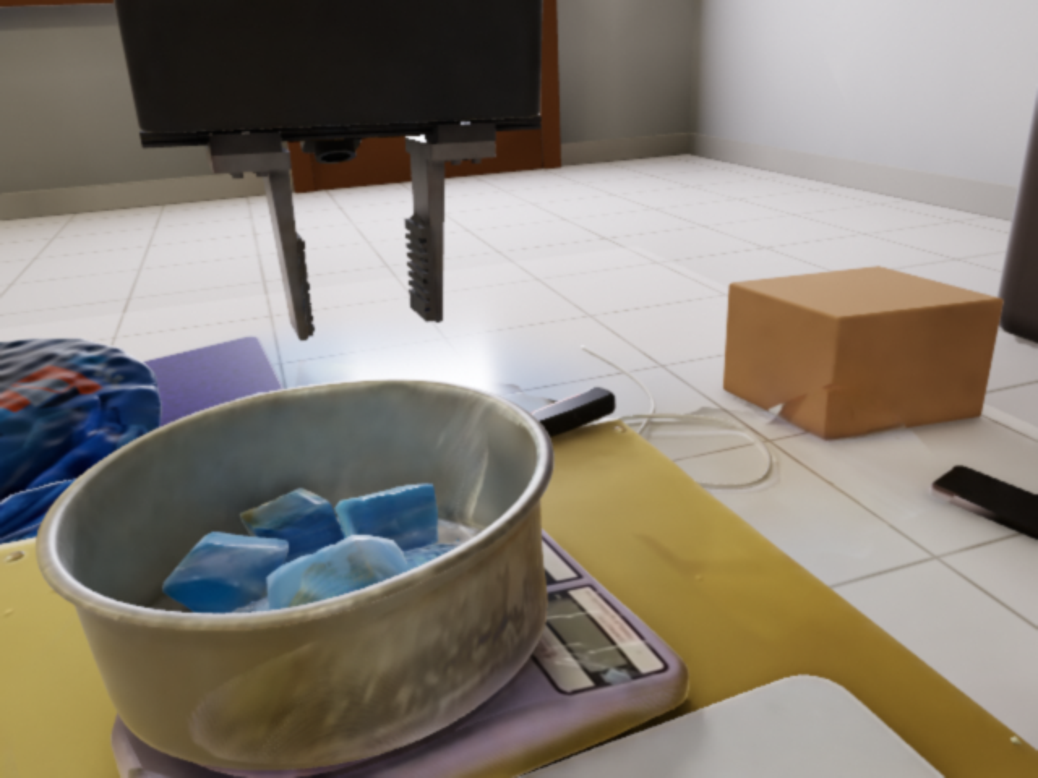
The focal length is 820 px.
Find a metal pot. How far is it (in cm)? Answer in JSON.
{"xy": [308, 692], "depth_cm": 26.2}
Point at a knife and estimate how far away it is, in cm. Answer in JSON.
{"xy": [581, 404], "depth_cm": 60.0}
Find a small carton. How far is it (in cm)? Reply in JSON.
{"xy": [875, 362], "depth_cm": 105.7}
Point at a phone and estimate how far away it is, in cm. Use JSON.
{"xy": [973, 487], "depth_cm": 94.4}
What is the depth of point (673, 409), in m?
1.205
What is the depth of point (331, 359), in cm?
147.0
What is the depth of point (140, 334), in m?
1.652
